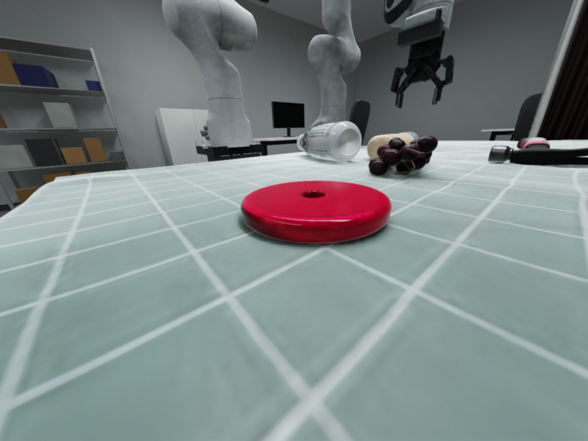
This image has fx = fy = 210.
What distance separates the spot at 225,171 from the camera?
Its depth is about 33.2 cm.
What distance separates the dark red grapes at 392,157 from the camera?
Its depth is about 23.5 cm.
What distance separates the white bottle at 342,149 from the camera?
Its depth is about 36.3 cm.
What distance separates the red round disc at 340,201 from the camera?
Its depth is about 12.2 cm.
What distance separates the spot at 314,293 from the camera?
Its depth is about 6.9 cm.
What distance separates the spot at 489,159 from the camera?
Its depth is about 31.4 cm.
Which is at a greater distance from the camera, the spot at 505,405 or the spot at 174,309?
The spot at 174,309 is more distant.
